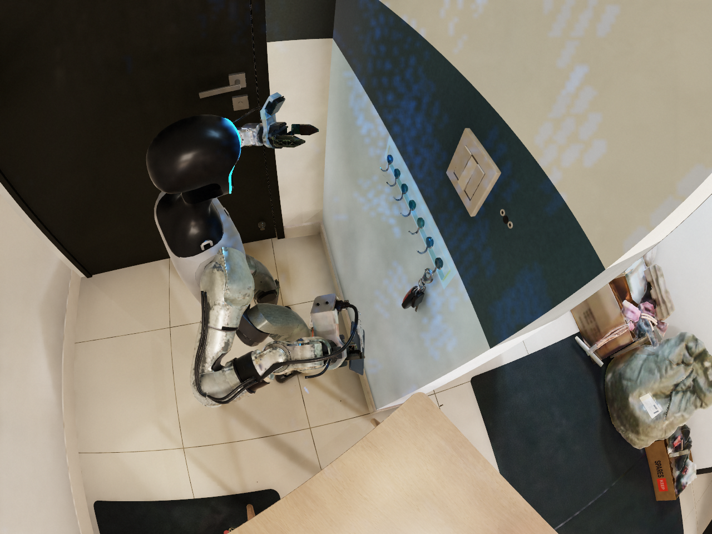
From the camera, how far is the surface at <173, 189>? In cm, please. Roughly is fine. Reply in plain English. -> The surface at <173, 189> sits about 39 cm away.
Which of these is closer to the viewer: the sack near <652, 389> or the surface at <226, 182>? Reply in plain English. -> The surface at <226, 182>, it seems.
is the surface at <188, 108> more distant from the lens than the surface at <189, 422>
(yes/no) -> no
